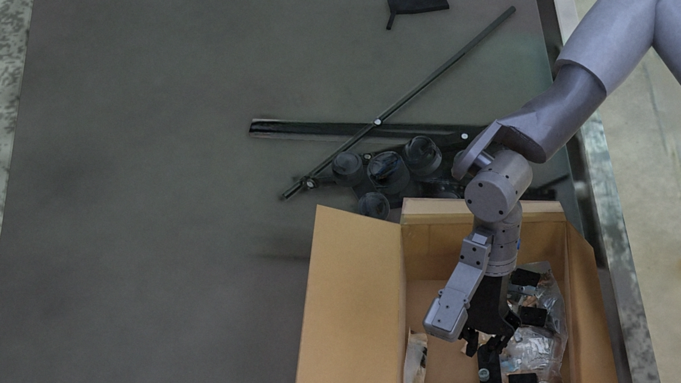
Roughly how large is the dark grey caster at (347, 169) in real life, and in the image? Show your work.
Real size ≈ 5.6 cm
Edge pixels: (344, 151), (350, 187)
Size in pixels = √((350 − 344)² + (187 − 151)²) = 36 px
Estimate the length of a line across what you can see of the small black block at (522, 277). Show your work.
Real size ≈ 3.7 cm
Edge pixels: (513, 275), (538, 282)
Size in pixels = √((538 − 513)² + (282 − 275)²) = 26 px
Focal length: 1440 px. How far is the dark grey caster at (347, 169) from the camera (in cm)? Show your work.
Distance from the camera = focal length × real size / size in pixels = 1440 × 5.6 / 36 = 224.0 cm
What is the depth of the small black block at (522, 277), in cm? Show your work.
Distance from the camera = focal length × real size / size in pixels = 1440 × 3.7 / 26 = 204.9 cm
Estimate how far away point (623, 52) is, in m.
1.71
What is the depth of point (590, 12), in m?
1.74
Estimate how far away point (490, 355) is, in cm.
181.4
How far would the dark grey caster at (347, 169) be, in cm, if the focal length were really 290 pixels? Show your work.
Distance from the camera = focal length × real size / size in pixels = 290 × 5.6 / 36 = 45.1 cm
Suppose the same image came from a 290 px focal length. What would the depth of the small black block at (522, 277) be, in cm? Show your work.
Distance from the camera = focal length × real size / size in pixels = 290 × 3.7 / 26 = 41.3 cm
